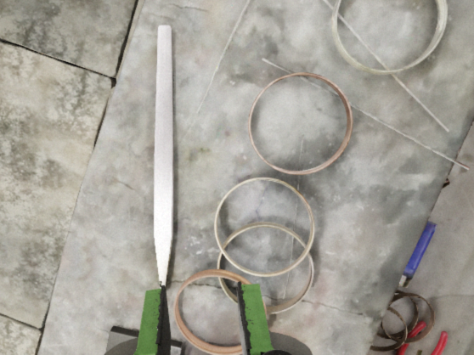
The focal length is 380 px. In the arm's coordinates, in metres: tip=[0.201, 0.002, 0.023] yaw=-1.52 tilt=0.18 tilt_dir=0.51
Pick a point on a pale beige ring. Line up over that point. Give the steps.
Pale beige ring: at (442, 5)
Spot straight below the gripper: (214, 232)
Gap right in the image ~ 0.135 m
Gap up in the image ~ 0.130 m
Image right, in the arm's axes = (cos(yaw), sin(yaw)) = (cos(-1.52), sin(-1.52)) = (0.051, -0.999)
Image up, in the arm's axes = (-sin(yaw), cos(yaw)) = (0.999, 0.051)
Move = gap right * image right + gap up * image up = 0.135 * (0.051, -0.999) + 0.130 * (0.999, 0.051) = (0.137, -0.128) m
New position = tip + move = (0.201, 0.002) + (0.137, -0.128) = (0.338, -0.126) m
Length of the move = sqrt(0.137**2 + (-0.128)**2) = 0.187 m
Lined up before the move (within 0.02 m)? 0.187 >= 0.02, so no
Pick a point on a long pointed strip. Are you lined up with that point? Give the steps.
Long pointed strip: at (163, 238)
Spot straight below the gripper: (214, 232)
Gap right in the image ~ -0.033 m
Gap up in the image ~ -0.001 m
Image right, in the arm's axes = (cos(yaw), sin(yaw)) = (cos(-1.52), sin(-1.52)) = (0.051, -0.999)
Image up, in the arm's axes = (-sin(yaw), cos(yaw)) = (0.999, 0.051)
Move = gap right * image right + gap up * image up = -0.033 * (0.051, -0.999) + (-0.001) * (0.999, 0.051) = (-0.003, 0.033) m
New position = tip + move = (0.201, 0.002) + (-0.003, 0.033) = (0.198, 0.035) m
Length of the move = sqrt((-0.003)**2 + 0.033**2) = 0.033 m
Lined up (within 0.02 m)? 0.033 >= 0.02, so no
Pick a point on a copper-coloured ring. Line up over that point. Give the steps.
Copper-coloured ring: at (189, 335)
Spot straight below the gripper: (214, 232)
Gap right in the image ~ -0.021 m
Gap up in the image ~ -0.072 m
Image right, in the arm's axes = (cos(yaw), sin(yaw)) = (cos(-1.52), sin(-1.52)) = (0.051, -0.999)
Image up, in the arm's axes = (-sin(yaw), cos(yaw)) = (0.999, 0.051)
Move = gap right * image right + gap up * image up = -0.021 * (0.051, -0.999) + (-0.072) * (0.999, 0.051) = (-0.073, 0.017) m
New position = tip + move = (0.201, 0.002) + (-0.073, 0.017) = (0.128, 0.019) m
Length of the move = sqrt((-0.073)**2 + 0.017**2) = 0.075 m
Lined up before the move (within 0.02 m)? 0.075 >= 0.02, so no
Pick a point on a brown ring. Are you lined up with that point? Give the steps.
Brown ring: at (403, 339)
Spot straight below the gripper: (214, 232)
Gap right in the image ~ 0.201 m
Gap up in the image ~ -0.191 m
Image right, in the arm's axes = (cos(yaw), sin(yaw)) = (cos(-1.52), sin(-1.52)) = (0.051, -0.999)
Image up, in the arm's axes = (-sin(yaw), cos(yaw)) = (0.999, 0.051)
Move = gap right * image right + gap up * image up = 0.201 * (0.051, -0.999) + (-0.191) * (0.999, 0.051) = (-0.181, -0.211) m
New position = tip + move = (0.201, 0.002) + (-0.181, -0.211) = (0.020, -0.209) m
Length of the move = sqrt((-0.181)**2 + (-0.211)**2) = 0.278 m
Lined up (within 0.02 m)? 0.278 >= 0.02, so no
